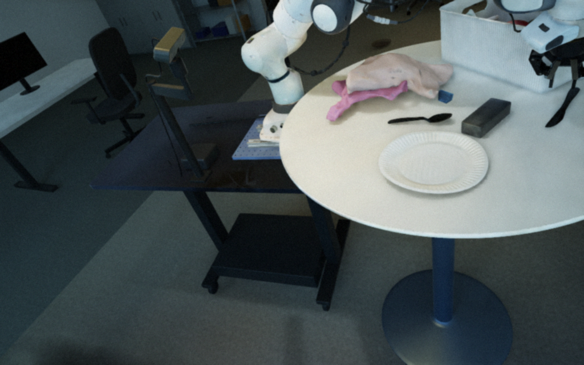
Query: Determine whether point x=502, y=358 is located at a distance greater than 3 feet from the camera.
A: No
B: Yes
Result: B: Yes
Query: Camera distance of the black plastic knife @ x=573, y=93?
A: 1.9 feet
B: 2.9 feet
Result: B: 2.9 feet
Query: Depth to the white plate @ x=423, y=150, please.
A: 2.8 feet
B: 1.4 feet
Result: A: 2.8 feet
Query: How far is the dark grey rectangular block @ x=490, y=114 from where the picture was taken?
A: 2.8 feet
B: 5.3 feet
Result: A: 2.8 feet
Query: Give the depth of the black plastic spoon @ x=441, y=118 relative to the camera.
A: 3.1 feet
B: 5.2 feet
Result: A: 3.1 feet
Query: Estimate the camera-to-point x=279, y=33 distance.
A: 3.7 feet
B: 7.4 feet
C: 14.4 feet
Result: A: 3.7 feet
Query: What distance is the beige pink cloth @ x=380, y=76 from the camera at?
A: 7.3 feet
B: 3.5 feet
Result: B: 3.5 feet
